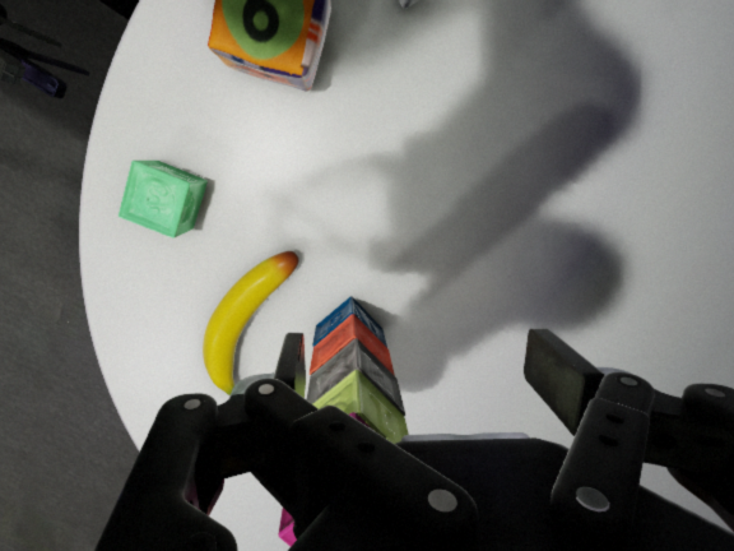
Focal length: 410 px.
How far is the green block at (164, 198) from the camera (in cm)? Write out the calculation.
Physical size ≈ 7.1 cm
Edges: (126, 186), (198, 210)
Size in pixels = √((198 - 126)² + (210 - 186)²) = 76 px
Distance = focal length · physical size / size in pixels = 410 · 7.1 / 76 = 38.3 cm
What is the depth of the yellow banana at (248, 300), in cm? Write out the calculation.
Physical size ≈ 14.8 cm
Edges: (209, 375), (272, 255)
Size in pixels = √((272 - 209)² + (375 - 255)²) = 136 px
Distance = focal length · physical size / size in pixels = 410 · 14.8 / 136 = 44.6 cm
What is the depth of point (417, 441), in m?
0.096
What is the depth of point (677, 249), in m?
0.430
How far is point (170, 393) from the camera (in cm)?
48.6
